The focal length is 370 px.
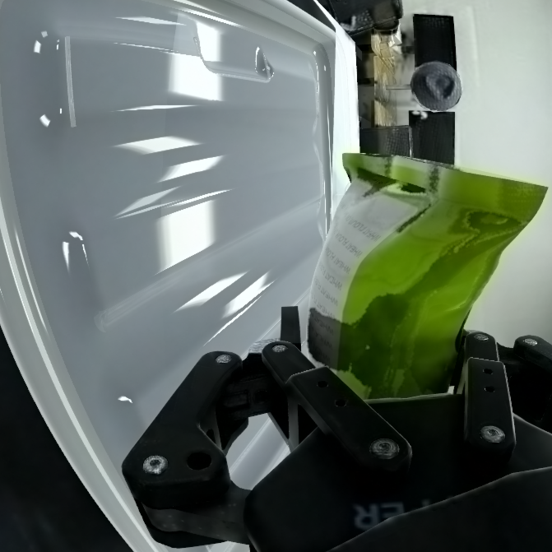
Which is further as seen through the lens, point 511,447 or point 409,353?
point 409,353

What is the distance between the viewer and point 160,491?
0.07 m

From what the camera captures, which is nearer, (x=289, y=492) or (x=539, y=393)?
(x=289, y=492)

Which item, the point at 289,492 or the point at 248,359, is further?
the point at 248,359

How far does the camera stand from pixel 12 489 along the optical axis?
7.3 cm

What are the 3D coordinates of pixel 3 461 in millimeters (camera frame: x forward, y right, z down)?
(72, -75, 49)

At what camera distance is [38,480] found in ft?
0.27

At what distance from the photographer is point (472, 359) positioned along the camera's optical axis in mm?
95

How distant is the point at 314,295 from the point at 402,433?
74 mm

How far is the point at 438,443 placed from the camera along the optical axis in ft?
0.24

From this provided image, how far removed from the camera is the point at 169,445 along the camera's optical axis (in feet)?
0.25

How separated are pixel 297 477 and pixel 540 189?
3.23 inches

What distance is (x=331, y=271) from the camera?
0.434ft

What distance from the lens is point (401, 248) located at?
0.332 feet

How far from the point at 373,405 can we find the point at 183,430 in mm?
49

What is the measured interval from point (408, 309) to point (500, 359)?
0.05 metres

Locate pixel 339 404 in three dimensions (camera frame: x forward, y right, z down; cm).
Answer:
(8.4, 1.5, 3.1)

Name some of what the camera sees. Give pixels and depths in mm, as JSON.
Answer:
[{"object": "green noodle packet", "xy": [421, 271], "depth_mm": 94}]
